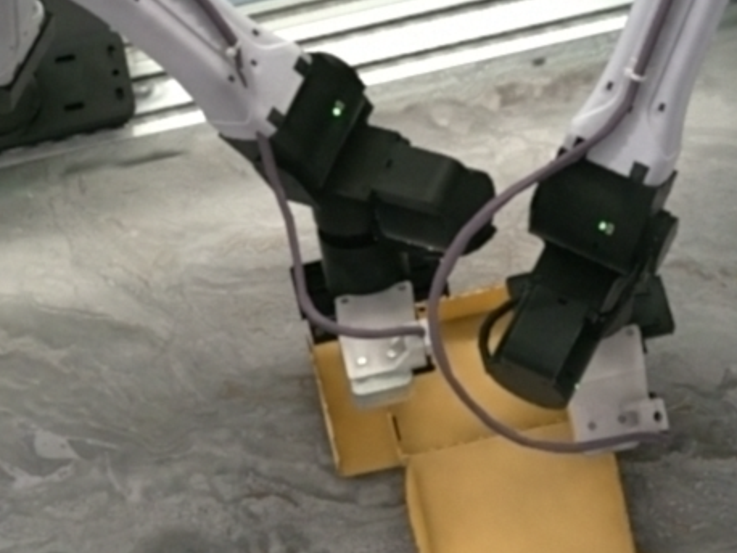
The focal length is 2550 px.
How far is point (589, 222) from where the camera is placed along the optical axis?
154.3cm

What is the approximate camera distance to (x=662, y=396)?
5.939 ft

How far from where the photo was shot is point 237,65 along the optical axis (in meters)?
1.560

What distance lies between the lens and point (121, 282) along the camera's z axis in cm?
186.4

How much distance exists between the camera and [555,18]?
1.914m

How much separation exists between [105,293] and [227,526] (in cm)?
20.0

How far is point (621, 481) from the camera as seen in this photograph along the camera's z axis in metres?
1.791

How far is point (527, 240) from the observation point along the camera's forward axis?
185.5 cm

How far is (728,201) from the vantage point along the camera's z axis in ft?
6.089

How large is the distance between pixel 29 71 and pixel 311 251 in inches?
9.74

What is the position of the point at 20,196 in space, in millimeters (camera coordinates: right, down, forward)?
(-260, -59, 1891)

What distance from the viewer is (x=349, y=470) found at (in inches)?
70.70

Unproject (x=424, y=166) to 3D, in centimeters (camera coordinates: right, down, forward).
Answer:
(3.5, -7.0, 162.1)

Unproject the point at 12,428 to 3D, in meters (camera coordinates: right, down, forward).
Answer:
(-0.258, 0.110, 1.831)

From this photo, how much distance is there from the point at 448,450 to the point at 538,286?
21.6cm
